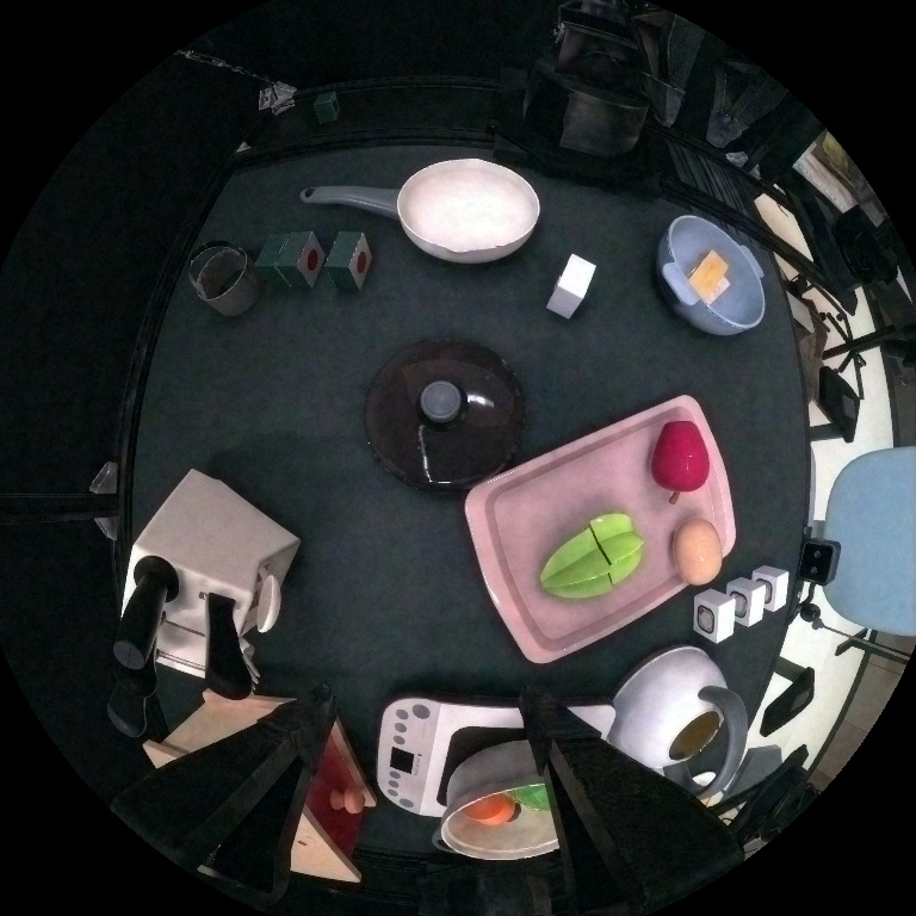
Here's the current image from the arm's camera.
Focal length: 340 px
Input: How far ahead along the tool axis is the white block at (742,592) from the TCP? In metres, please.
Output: 0.109
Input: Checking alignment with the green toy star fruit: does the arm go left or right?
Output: right
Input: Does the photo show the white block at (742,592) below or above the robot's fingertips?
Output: above
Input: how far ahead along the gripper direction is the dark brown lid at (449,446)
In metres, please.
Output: 0.147
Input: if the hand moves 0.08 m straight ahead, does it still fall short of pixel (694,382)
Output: yes
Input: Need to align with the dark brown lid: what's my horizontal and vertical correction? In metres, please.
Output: right: 0.004; up: 0.050
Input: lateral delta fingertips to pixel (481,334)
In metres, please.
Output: right: 0.027
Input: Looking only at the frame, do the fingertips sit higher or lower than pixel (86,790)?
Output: higher
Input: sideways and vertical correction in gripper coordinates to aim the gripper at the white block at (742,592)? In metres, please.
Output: right: 0.265; down: 0.072
